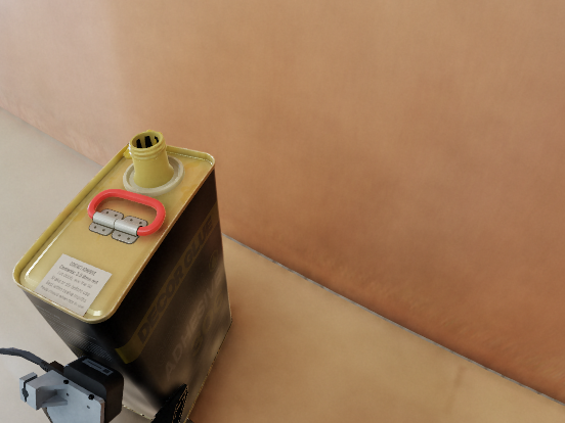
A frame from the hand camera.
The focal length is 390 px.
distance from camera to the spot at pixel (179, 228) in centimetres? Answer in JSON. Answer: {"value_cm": 26.3}
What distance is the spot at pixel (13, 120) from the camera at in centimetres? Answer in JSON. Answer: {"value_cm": 83.6}
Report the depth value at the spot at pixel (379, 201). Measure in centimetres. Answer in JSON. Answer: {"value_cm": 38.1}
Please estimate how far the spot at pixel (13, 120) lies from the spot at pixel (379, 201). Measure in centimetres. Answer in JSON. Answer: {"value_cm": 95.8}
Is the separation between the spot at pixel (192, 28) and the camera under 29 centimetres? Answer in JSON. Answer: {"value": false}
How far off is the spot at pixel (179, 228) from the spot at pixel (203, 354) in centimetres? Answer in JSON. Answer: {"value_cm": 18.3}
